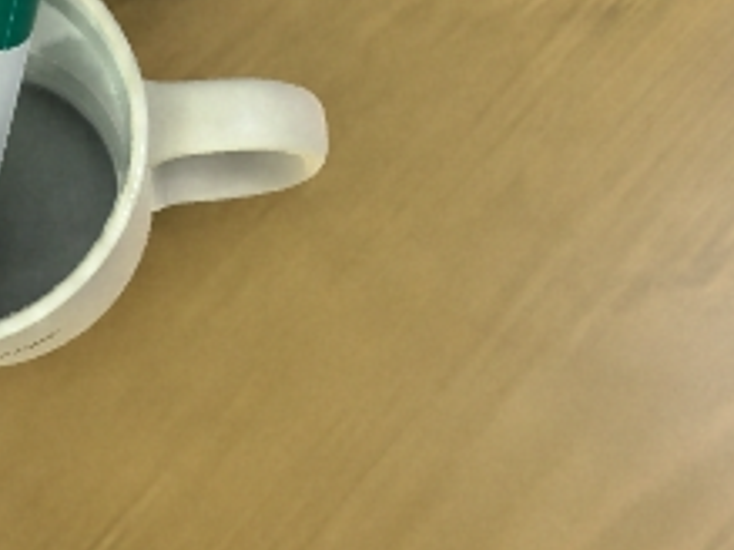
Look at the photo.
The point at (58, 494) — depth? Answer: 385mm
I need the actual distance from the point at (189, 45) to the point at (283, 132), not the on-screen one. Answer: 110mm
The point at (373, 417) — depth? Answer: 397mm
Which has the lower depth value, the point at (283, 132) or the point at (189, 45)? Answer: the point at (283, 132)
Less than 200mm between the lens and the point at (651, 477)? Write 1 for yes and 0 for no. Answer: 0
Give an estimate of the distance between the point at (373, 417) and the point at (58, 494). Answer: 88mm
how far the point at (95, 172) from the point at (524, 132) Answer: 125mm
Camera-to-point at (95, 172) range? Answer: 373mm
